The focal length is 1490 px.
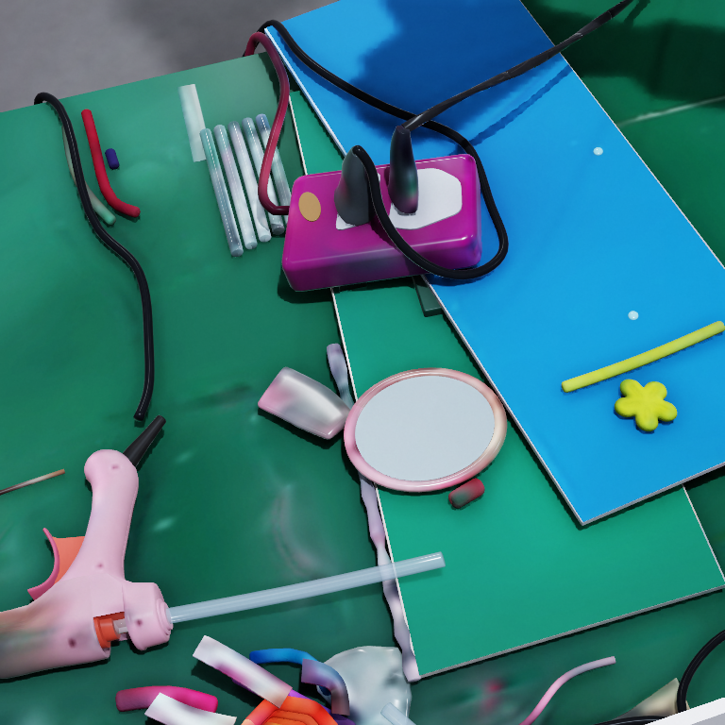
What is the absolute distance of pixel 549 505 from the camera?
2.546 feet

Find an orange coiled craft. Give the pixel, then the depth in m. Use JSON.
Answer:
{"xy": [309, 709], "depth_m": 0.709}

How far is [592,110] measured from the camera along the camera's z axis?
906mm

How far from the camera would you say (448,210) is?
0.830m

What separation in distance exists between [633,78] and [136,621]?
477 millimetres

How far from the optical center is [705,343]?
31.87 inches

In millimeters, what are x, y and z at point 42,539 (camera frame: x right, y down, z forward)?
(-169, 93, 786)

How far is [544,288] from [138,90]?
0.309 m

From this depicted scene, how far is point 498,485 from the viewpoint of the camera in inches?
30.85

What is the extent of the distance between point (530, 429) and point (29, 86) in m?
1.340

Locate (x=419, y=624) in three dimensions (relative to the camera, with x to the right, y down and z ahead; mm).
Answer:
(28, 130, 742)

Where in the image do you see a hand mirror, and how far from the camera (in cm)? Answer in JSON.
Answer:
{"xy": [398, 429], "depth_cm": 79.3}

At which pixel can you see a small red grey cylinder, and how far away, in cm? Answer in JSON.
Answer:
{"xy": [462, 496], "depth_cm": 77.0}

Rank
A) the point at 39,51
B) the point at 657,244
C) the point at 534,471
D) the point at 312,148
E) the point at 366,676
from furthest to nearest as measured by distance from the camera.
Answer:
the point at 39,51, the point at 312,148, the point at 657,244, the point at 534,471, the point at 366,676

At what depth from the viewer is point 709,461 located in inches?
30.32

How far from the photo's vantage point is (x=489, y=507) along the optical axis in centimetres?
77.7

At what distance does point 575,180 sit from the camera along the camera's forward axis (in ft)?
2.877

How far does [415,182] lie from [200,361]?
0.519 feet

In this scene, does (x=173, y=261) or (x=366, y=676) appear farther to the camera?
(x=173, y=261)

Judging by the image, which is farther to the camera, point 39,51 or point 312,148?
point 39,51
